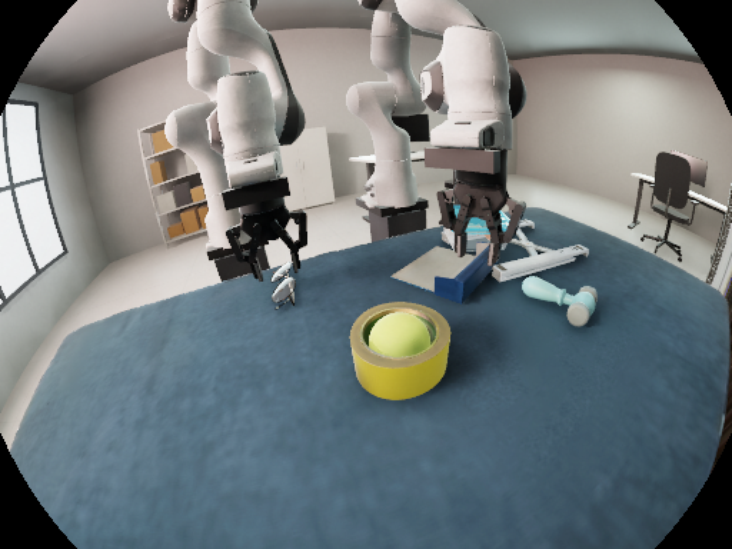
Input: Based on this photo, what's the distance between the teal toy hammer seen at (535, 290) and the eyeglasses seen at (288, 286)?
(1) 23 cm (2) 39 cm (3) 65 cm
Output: (2) 39 cm
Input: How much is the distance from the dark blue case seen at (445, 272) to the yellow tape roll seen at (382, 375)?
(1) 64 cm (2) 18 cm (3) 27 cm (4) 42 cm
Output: (3) 27 cm
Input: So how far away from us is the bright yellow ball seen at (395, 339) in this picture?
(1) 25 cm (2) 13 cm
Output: (1) 25 cm
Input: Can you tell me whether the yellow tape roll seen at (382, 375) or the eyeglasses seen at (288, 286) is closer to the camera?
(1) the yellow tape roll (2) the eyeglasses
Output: (1) the yellow tape roll
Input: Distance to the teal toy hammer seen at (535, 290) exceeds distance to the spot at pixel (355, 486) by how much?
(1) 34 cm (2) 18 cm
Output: (2) 18 cm
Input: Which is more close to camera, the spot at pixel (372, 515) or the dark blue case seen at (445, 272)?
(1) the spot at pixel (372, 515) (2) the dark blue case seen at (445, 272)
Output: (1) the spot at pixel (372, 515)
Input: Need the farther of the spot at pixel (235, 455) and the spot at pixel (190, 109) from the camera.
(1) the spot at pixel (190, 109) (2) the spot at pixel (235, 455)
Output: (1) the spot at pixel (190, 109)
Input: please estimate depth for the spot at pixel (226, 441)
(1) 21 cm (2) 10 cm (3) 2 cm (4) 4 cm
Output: (1) 21 cm
